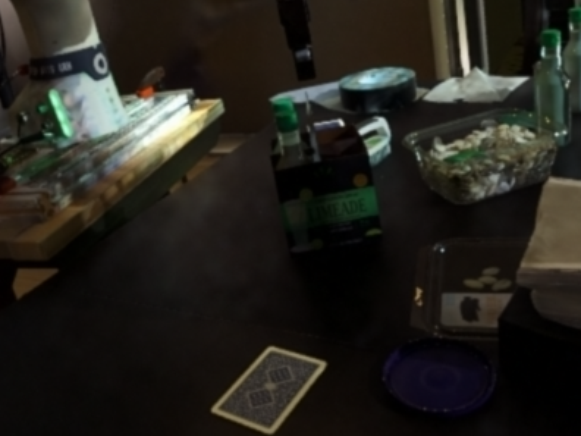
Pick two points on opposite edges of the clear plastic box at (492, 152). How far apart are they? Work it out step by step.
Physical size ≈ 18.6 cm
Edges: (421, 173), (567, 132)
Apparent size = √((567 − 421)² + (173 − 132)²) = 152 px
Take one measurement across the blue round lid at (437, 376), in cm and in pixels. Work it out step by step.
Physical size ≈ 8.9 cm
Edges: (383, 376), (495, 376)
Apparent size = 495 − 383 = 112 px
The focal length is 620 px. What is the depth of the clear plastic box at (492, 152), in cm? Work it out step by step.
Distance = focal length × physical size ÷ apparent size = 620 × 18.6 ÷ 152 = 75.9 cm
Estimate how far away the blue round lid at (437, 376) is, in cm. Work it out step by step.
Distance = focal length × physical size ÷ apparent size = 620 × 8.9 ÷ 112 = 49.3 cm
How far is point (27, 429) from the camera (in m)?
0.532
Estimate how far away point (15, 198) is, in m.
0.839
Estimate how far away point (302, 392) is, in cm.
51.3
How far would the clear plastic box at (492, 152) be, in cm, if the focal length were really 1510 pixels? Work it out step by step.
Distance = focal length × physical size ÷ apparent size = 1510 × 18.6 ÷ 152 = 184.8 cm
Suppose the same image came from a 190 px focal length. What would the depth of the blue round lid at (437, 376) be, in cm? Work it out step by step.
Distance = focal length × physical size ÷ apparent size = 190 × 8.9 ÷ 112 = 15.1 cm
